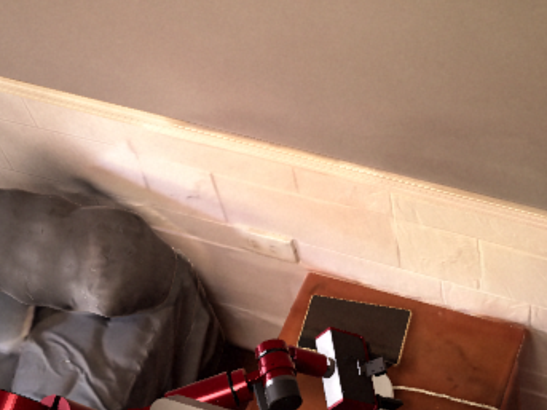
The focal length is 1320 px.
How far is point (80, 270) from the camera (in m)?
2.52
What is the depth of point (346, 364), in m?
2.34
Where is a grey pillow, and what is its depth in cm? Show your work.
Position in the image: (2, 248)
Opposite edges: (24, 302), (44, 193)
Apparent span = sqrt((44 - 24)^2 + (302 - 193)^2) = 111 px
Actual span: about 22.3 cm
Distance from the camera = focal length * actual span / apparent span = 1320 * 22.3 / 111 = 265.2 cm
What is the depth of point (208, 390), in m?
2.20
